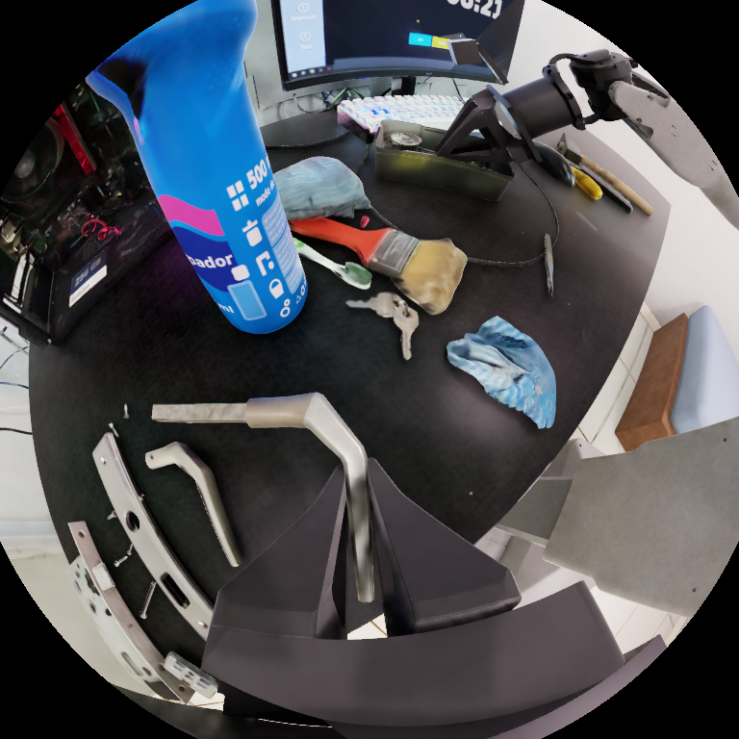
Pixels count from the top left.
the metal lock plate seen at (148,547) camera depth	0.129 m
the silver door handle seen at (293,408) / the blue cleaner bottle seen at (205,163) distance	0.104 m
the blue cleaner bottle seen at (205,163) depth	0.074 m
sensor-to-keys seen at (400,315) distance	0.199 m
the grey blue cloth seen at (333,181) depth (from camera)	0.209 m
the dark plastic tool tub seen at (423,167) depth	0.242 m
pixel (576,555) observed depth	0.223 m
